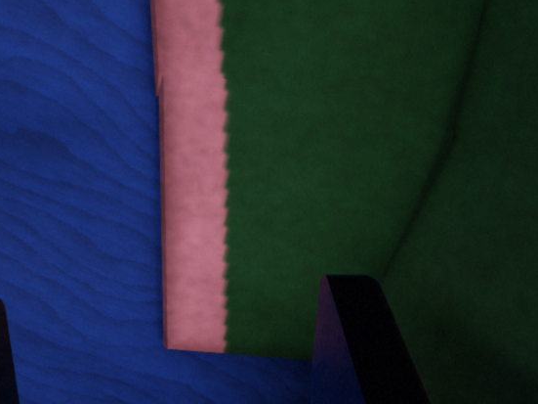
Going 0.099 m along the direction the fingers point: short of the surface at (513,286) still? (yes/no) No
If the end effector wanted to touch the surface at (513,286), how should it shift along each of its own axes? The gripper should go 6.7 cm to the right, 2.3 cm down and 4.6 cm forward.
